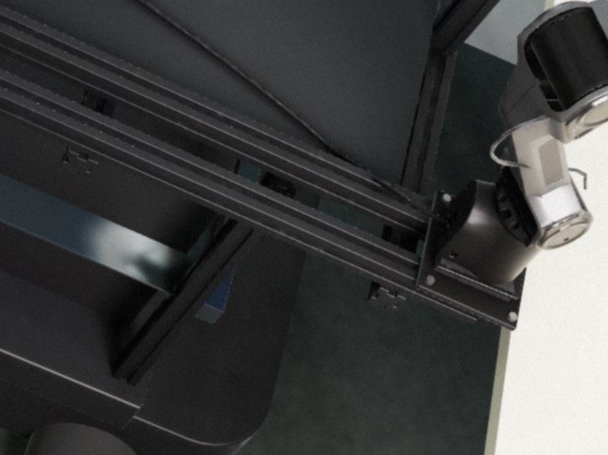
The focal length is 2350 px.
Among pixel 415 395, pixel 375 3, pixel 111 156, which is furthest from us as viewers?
pixel 415 395

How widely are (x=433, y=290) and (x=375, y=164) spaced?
166 mm

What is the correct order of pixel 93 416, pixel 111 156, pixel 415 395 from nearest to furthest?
pixel 111 156 < pixel 93 416 < pixel 415 395

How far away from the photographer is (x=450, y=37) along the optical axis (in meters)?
2.525

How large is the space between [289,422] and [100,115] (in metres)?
0.942

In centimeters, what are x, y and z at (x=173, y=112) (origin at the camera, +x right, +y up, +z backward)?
(-12.8, 11.3, -231.0)

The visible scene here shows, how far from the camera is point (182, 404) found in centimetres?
282.6

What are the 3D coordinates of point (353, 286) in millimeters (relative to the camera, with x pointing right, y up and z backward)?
(69, -82, -3273)

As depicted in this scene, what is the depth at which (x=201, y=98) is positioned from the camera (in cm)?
232.8

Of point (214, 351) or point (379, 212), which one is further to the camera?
point (214, 351)

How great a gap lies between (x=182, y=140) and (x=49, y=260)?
0.237 meters

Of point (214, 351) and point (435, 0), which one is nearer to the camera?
point (435, 0)

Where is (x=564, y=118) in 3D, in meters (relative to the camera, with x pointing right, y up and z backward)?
(0.218, 0.092, -1.973)

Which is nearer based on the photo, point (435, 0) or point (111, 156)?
point (111, 156)

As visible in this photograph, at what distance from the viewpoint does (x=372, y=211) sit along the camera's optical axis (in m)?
2.376

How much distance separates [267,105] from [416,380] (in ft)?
3.053

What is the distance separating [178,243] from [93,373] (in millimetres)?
209

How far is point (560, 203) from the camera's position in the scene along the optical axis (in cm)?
220.1

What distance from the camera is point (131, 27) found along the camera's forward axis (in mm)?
2366

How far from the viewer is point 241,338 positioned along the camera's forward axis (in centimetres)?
291.1

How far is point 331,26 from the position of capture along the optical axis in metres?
2.483

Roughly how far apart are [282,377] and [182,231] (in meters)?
0.581

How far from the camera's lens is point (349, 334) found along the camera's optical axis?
3228 millimetres
